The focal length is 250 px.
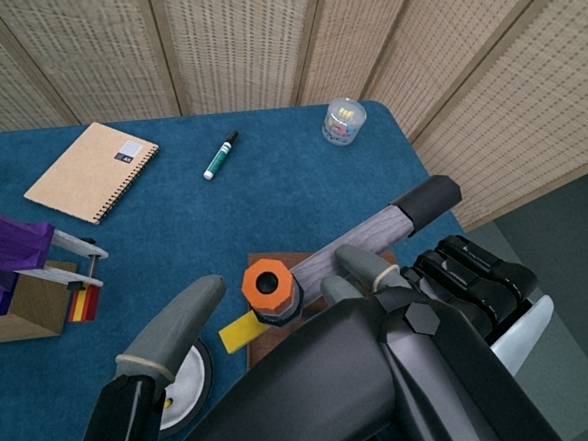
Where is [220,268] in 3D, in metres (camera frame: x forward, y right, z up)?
(0.476, -0.142, -0.092)

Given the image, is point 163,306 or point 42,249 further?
point 163,306

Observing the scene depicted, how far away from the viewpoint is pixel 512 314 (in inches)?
5.25

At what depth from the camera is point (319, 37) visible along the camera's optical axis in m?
0.961

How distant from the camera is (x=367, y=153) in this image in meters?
0.676

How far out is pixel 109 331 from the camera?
0.401m

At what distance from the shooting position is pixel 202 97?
977 mm

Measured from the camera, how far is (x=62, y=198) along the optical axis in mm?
470

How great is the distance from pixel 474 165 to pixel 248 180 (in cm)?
98.1

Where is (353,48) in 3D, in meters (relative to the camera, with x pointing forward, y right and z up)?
(1.112, 0.261, 0.759)

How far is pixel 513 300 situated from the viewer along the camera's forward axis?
127 mm

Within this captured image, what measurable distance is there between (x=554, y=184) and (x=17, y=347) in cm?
150.1

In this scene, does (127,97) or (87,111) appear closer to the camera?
(127,97)

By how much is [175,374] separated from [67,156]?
627 millimetres

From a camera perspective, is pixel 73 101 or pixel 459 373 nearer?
pixel 459 373

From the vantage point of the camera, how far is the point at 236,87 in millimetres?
995

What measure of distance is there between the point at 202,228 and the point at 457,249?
0.452m

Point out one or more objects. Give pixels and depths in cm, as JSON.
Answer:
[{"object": "purple toy vehicle", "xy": [12, 282], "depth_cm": 30.6}, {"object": "red yellow block", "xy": [84, 314], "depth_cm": 27.0}, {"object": "orange hollow cylinder", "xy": [284, 286], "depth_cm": 11.1}, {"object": "clear round tub", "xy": [343, 127], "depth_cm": 60.8}, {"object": "spiral notebook", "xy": [67, 190], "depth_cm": 47.8}]
